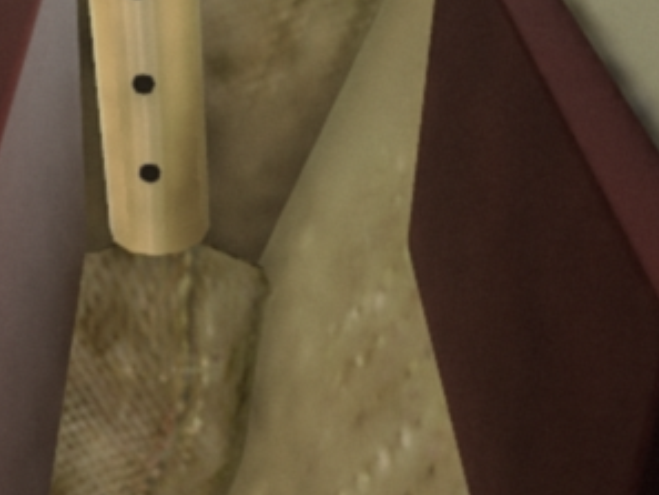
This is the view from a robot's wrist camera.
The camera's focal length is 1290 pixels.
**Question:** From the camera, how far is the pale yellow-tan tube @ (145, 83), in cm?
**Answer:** 17.4 cm

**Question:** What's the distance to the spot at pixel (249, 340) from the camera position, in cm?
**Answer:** 20.8 cm

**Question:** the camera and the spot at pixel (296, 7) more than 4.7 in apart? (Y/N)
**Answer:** Y

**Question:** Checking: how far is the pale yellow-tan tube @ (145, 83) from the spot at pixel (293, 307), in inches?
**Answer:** 1.9 in

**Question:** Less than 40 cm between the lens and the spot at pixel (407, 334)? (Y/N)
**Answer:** Y

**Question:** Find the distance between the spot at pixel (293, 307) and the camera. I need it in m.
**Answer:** 0.204 m

